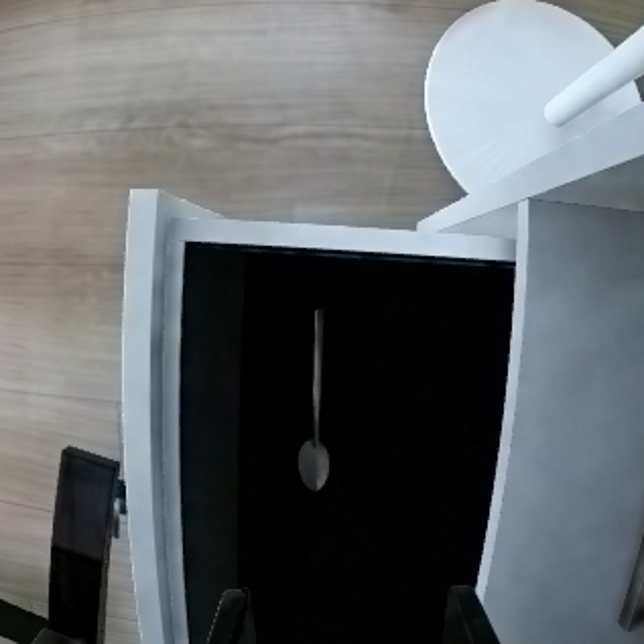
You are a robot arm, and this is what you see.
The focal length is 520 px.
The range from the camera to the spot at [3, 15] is 58.8 centimeters.
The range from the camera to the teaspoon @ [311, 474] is 46.9 centimeters.
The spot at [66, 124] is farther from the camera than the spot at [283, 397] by 13.5 centimeters.
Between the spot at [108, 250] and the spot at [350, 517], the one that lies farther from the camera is the spot at [108, 250].
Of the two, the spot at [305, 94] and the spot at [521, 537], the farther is the spot at [305, 94].
